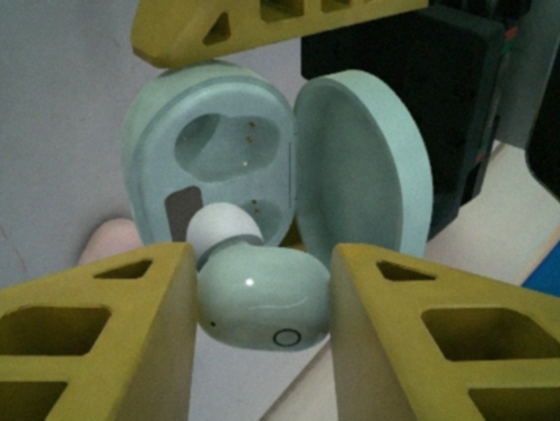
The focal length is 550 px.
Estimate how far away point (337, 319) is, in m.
0.073
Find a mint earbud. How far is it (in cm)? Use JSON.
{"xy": [266, 288], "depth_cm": 7.6}
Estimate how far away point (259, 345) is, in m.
0.079
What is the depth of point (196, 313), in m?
0.080
